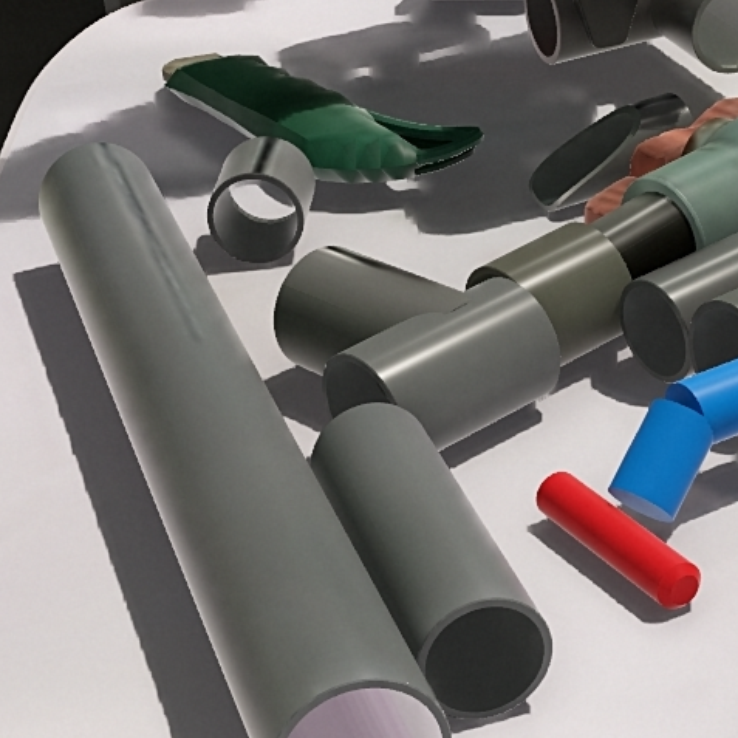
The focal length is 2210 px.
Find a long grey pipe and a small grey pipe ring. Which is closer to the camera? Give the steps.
Long grey pipe: pixel (381, 717), depth ≈ 44.2 cm
Small grey pipe ring: pixel (225, 225), depth ≈ 65.6 cm
Compare the depths: 44.2 < 65.6
Closer to the camera: long grey pipe
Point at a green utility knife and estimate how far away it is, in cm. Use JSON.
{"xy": [347, 130], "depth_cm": 67.6}
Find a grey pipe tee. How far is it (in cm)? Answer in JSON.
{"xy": [502, 338], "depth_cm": 52.9}
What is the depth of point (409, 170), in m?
0.668
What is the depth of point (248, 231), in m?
0.664
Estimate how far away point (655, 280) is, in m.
0.540
